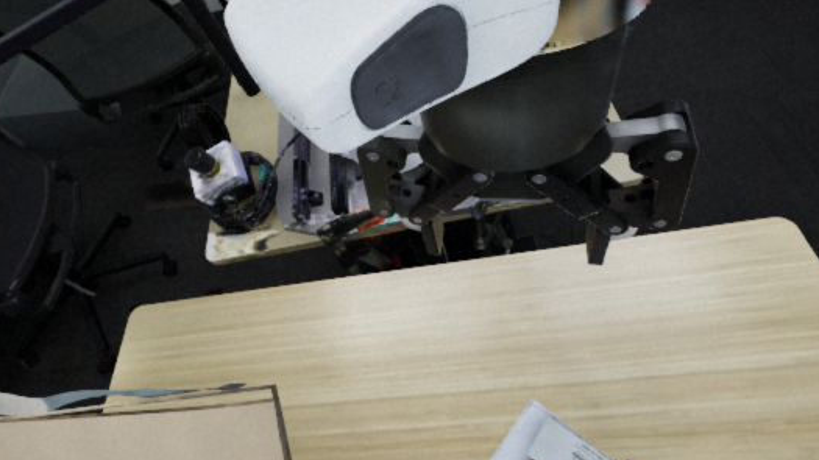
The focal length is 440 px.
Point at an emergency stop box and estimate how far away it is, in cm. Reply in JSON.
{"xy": [214, 173], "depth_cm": 70.0}
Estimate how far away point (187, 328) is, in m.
0.654
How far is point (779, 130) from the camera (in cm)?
144.2
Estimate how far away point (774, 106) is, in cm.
149.0
